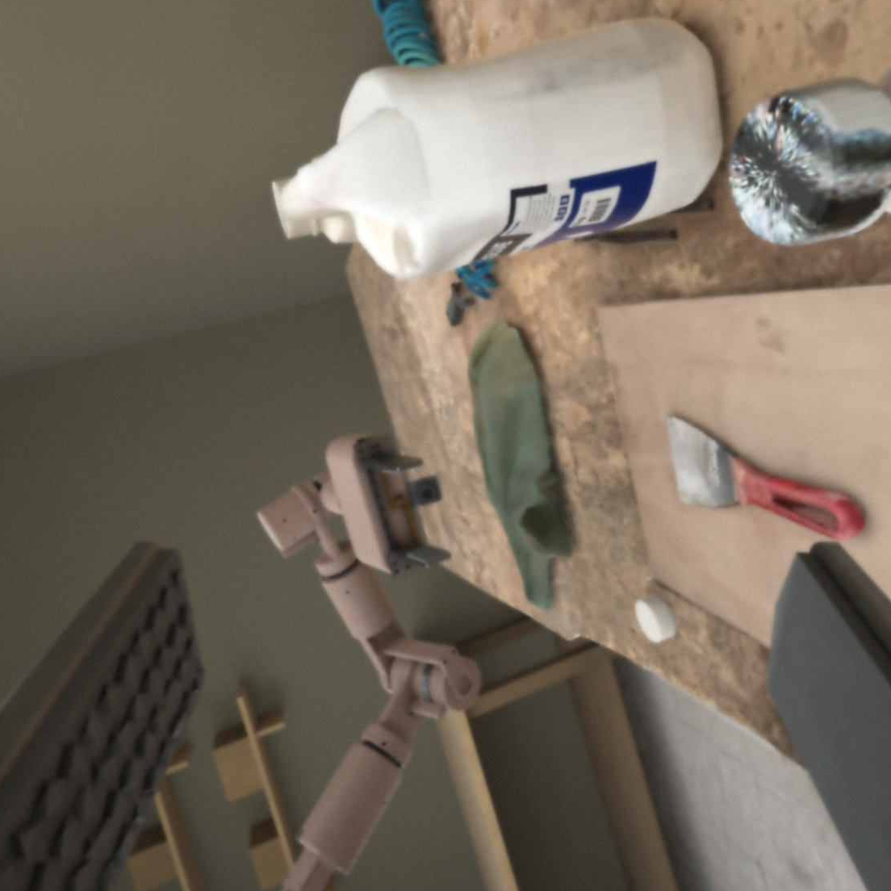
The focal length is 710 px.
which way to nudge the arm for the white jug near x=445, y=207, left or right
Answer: Left for the white jug near x=445, y=207.
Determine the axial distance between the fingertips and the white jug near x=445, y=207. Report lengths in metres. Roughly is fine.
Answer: Around 0.34 metres to go.
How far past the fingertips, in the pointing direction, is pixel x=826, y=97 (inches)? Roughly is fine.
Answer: Roughly 2 inches ahead of the tips.
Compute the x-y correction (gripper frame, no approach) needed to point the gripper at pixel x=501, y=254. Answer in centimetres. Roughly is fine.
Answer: Move the gripper 2 centimetres right and 4 centimetres down.
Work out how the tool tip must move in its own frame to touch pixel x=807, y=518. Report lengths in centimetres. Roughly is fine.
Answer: In the end effector's own frame, reaching pixel x=807, y=518 takes a move of 22 centimetres right, 19 centimetres down and 32 centimetres forward.
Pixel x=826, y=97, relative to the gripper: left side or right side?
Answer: From what I can see, right.
